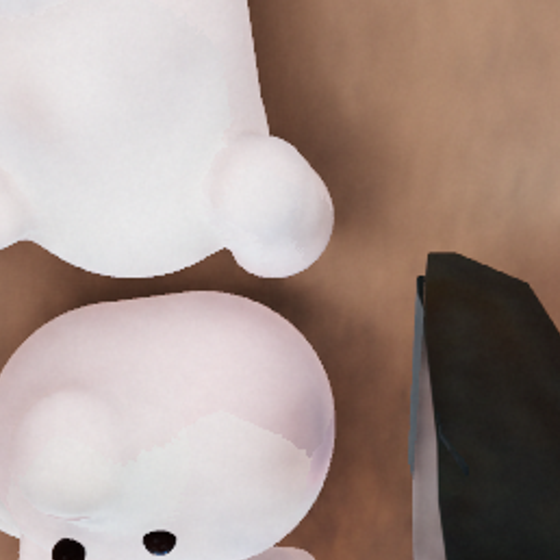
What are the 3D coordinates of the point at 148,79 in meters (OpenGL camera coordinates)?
(-0.012, 0.018, -0.145)

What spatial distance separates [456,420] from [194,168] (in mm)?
36

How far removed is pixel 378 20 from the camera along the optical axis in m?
0.171

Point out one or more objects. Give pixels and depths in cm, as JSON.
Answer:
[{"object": "plush animal", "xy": [166, 118], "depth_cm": 14.8}]

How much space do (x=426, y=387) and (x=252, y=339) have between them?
3.0cm

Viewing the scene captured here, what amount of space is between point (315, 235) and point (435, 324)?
1.9cm

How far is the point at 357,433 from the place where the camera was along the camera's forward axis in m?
0.202

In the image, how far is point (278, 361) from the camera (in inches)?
6.72

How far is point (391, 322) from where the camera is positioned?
193mm

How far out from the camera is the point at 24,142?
149 millimetres

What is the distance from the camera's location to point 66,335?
0.176m

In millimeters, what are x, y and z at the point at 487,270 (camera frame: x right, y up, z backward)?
(20, 1, -157)

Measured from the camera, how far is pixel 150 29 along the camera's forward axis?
0.144 meters

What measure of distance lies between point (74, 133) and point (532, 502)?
53mm

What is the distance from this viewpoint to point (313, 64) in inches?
6.85
